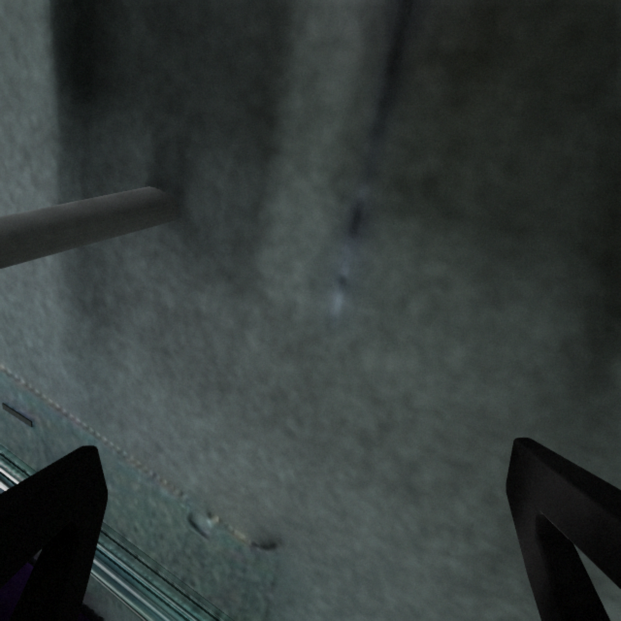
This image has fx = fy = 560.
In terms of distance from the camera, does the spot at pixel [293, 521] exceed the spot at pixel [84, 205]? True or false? true
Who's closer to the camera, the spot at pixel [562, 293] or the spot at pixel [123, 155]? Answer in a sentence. Of the spot at pixel [562, 293] and the spot at pixel [123, 155], the shallower in depth is the spot at pixel [562, 293].
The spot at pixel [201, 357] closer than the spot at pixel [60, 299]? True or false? true
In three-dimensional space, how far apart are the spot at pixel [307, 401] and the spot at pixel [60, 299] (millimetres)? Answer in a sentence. The straight-line distance between the spot at pixel [307, 401] and the spot at pixel [60, 299] is 468 mm.
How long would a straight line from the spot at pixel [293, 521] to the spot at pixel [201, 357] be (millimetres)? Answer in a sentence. The estimated distance from the spot at pixel [201, 357] to the spot at pixel [293, 521] is 256 mm.
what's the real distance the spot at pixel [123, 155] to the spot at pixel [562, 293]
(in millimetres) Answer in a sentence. distance from the spot at pixel [123, 155] to the spot at pixel [562, 293] is roughly 540 mm
